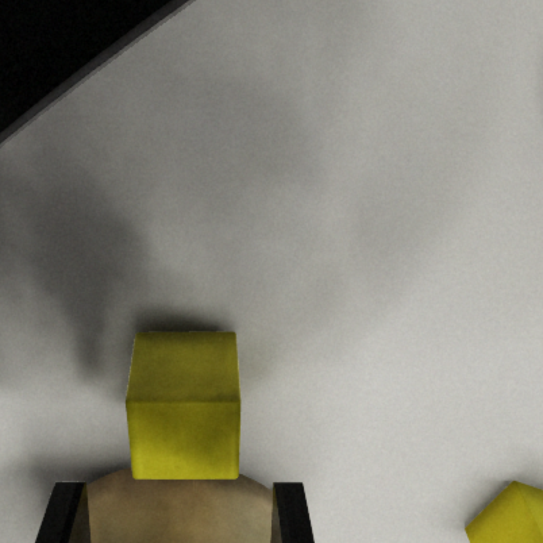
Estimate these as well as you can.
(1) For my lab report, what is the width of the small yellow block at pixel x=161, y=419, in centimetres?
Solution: Roughly 3.0 cm.
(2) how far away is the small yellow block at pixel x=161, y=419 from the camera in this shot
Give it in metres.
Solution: Roughly 0.170 m.
